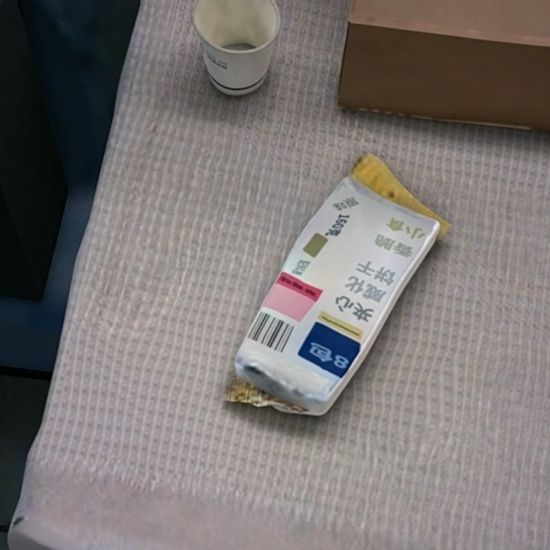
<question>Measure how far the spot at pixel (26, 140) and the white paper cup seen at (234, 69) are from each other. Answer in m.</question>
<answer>0.34</answer>
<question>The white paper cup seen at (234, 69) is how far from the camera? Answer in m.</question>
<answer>1.35</answer>
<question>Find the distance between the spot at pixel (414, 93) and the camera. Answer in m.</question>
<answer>1.36</answer>
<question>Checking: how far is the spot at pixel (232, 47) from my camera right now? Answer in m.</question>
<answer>1.41</answer>
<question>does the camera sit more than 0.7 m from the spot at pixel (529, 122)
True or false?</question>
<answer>True</answer>
